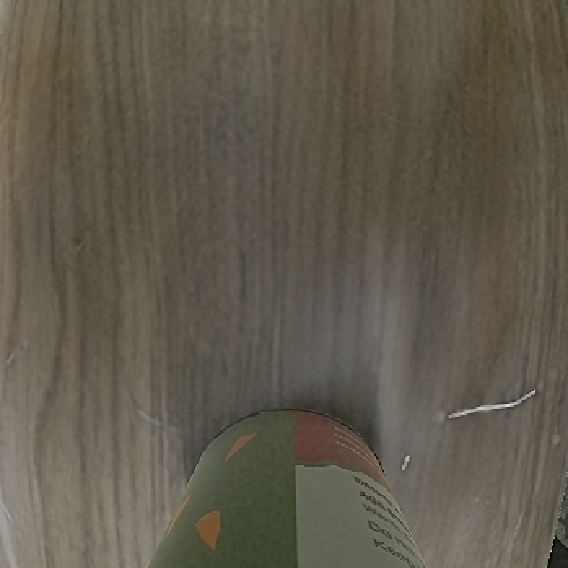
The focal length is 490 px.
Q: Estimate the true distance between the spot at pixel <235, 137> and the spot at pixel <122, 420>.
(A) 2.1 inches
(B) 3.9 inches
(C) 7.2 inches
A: B
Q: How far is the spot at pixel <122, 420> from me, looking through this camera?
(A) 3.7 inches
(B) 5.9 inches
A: B
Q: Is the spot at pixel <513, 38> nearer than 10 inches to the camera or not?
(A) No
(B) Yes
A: B
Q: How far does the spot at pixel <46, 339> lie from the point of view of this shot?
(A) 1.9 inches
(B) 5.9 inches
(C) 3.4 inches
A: B
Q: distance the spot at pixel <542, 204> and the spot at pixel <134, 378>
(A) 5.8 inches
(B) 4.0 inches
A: A
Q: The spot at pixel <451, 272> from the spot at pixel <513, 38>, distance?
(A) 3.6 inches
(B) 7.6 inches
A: A
